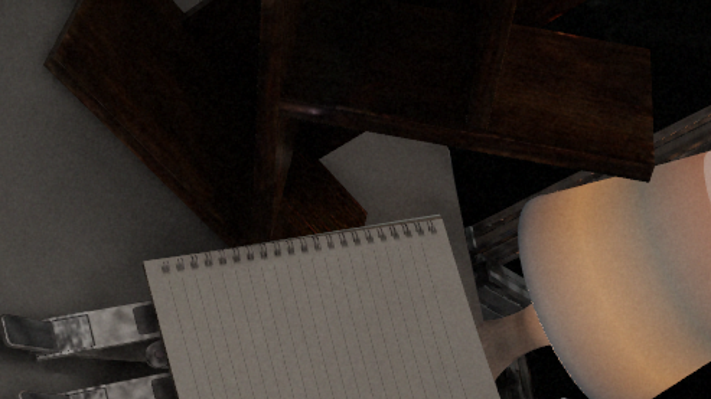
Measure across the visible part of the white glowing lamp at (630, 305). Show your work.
Actual span: about 17.3 cm
Endpoints: (590, 183), (660, 393)
Span in the image = sqrt((660 - 590)^2 + (393 - 183)^2) = 221 px
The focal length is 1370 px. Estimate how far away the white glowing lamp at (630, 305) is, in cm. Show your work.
Distance from the camera = focal length * actual span / span in the image = 1370 * 17.3 / 221 = 107.2 cm
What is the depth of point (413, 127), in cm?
88.7
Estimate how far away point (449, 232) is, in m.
1.291
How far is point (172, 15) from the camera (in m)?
1.011
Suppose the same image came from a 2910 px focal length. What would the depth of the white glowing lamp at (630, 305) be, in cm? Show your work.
Distance from the camera = focal length * actual span / span in the image = 2910 * 17.3 / 221 = 227.8 cm
